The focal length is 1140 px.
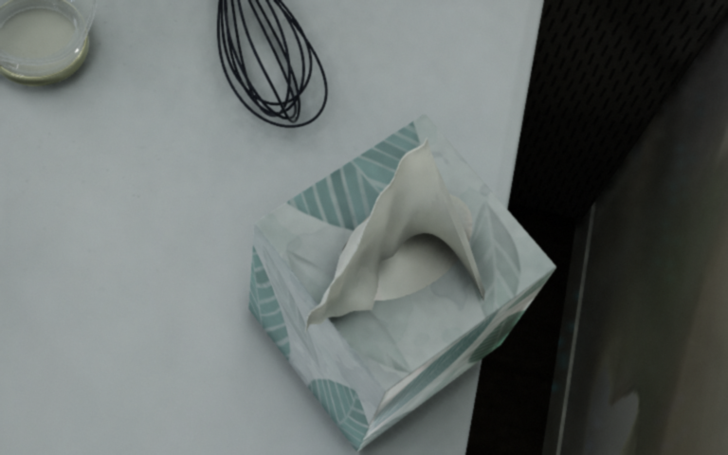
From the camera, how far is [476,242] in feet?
1.92

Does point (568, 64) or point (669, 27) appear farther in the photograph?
point (568, 64)

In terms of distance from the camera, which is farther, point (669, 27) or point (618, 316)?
point (618, 316)

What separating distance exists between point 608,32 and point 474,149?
1.352 feet

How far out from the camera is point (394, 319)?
0.56m

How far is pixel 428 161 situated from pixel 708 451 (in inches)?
17.12

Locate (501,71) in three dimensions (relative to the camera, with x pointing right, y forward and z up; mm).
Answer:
(95, 784, 108)

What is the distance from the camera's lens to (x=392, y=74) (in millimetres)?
773

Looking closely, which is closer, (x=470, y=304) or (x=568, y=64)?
(x=470, y=304)

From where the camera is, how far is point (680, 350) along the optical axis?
38.04 inches

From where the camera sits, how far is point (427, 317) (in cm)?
56.5

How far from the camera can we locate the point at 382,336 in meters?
0.56

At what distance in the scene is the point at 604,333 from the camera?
1240 millimetres

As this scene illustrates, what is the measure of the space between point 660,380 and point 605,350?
0.22 metres

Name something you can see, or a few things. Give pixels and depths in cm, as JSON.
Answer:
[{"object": "dark whisk", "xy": [273, 114], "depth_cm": 72.4}, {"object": "gold jar lid", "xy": [33, 81], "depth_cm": 73.2}, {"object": "tissue box", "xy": [421, 181], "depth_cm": 53.0}]

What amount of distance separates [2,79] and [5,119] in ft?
0.10

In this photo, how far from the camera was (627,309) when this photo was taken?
3.826 feet

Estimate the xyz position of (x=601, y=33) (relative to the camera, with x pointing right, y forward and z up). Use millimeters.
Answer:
(233, 1112, 190)
